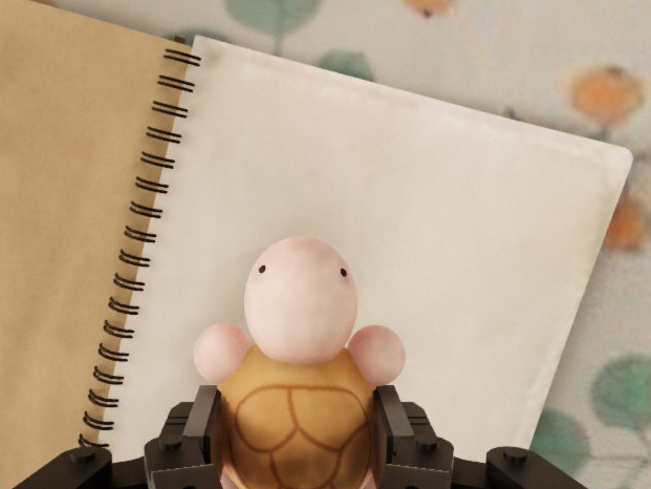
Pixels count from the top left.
Query: Nearer to camera: the small orange toy turtle seen at (312,436), or the surface at (203,161)?
A) the small orange toy turtle seen at (312,436)
B) the surface at (203,161)
Result: A
Query: Quick sanity check: the surface at (33,259) more than 18 inches out from the camera?
A) Yes
B) No
Result: B
Query: Looking at this photo, what's the depth of the surface at (345,165)?
A) 14.6 inches
B) 9.7 inches
Result: B
Query: Estimate the distance between the camera and the surface at (480,240).
A) 9.8 inches
B) 19.3 inches
Result: A
Query: How far off is the surface at (153,281) from whoever took this picture?
A) 9.7 inches
B) 4.6 inches
Result: A
Query: Say the depth of the surface at (27,258).
A) 4.5 inches
B) 9.8 inches
C) 21.3 inches
D) 46.3 inches
Result: B
Query: Please determine how far apart the surface at (153,281) and the small orange toy turtle seen at (312,436) are.
A) 3.6 inches
B) 5.2 inches
Result: A
